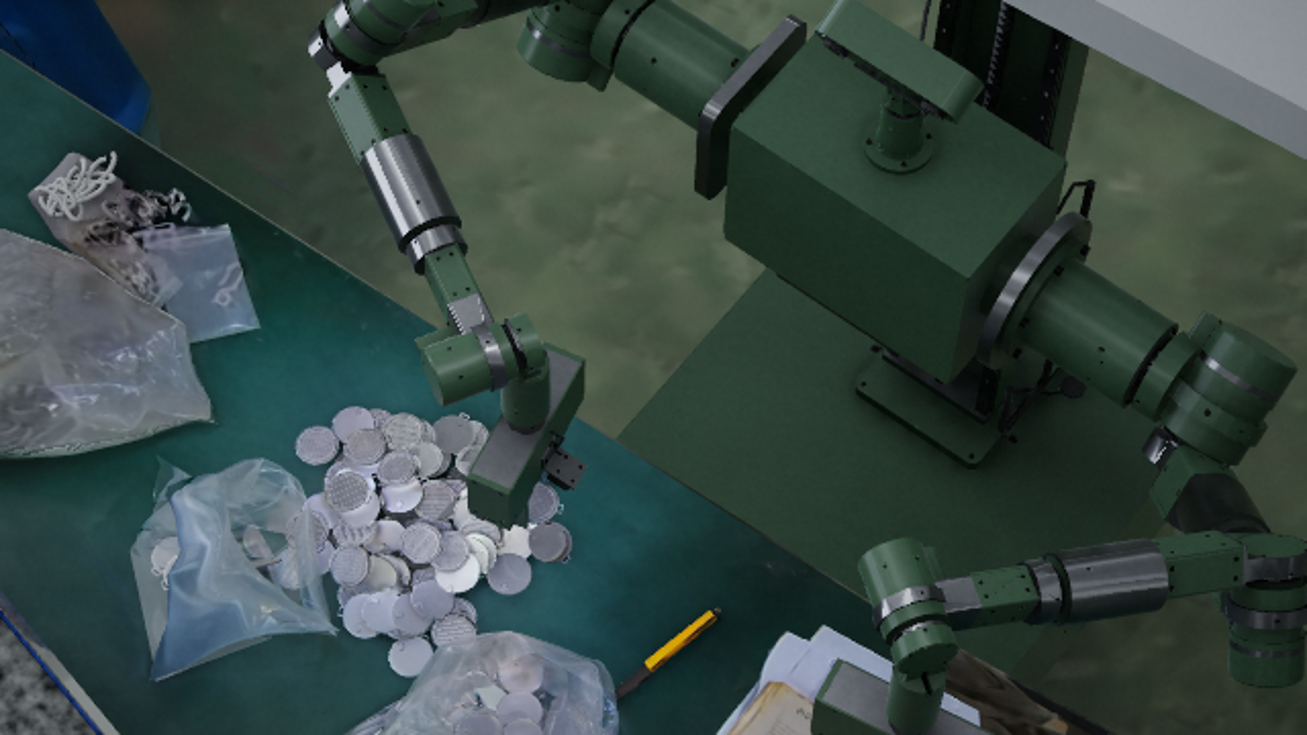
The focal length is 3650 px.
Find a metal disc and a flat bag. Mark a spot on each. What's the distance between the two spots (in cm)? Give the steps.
Metal disc: at (354, 556), depth: about 341.3 cm
Flat bag: at (221, 299), depth: about 355.9 cm
Difference across the image: about 28.1 cm
Depth difference = 355.9 - 341.3 = 14.6 cm
Distance = sqrt(difference across the image^2 + depth difference^2) = sqrt(28.1^2 + 14.6^2) = 31.7 cm
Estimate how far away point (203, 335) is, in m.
3.539
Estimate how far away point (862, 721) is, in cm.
296.0
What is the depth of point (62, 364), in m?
3.469
